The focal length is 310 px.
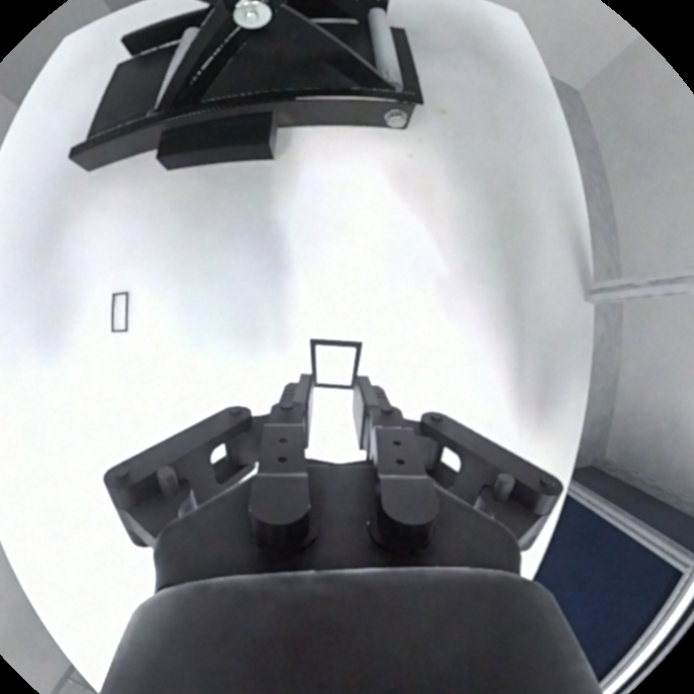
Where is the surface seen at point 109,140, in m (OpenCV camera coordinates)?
(-0.237, -0.215, 0.196)

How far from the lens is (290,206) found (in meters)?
0.253

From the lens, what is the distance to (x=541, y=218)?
0.270 meters

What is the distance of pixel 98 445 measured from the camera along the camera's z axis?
24.5 centimetres

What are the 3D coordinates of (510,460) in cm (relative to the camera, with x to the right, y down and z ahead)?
(5.1, 3.4, 8.2)

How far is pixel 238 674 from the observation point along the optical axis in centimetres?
1.3

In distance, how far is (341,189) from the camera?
0.256 meters

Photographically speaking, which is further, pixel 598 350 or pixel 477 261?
pixel 598 350

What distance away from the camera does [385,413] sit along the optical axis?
111 mm

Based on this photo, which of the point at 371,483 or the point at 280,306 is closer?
the point at 371,483

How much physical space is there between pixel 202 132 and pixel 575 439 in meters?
0.509

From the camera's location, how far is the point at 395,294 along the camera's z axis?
0.858 ft

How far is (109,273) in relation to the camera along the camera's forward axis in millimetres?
242

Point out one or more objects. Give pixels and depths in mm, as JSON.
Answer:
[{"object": "lift", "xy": [252, 26], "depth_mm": 130}]

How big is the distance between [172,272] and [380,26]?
14.54 inches

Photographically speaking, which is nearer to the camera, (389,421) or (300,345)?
(389,421)

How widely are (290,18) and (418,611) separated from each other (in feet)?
0.992

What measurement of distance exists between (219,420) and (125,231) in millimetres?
273
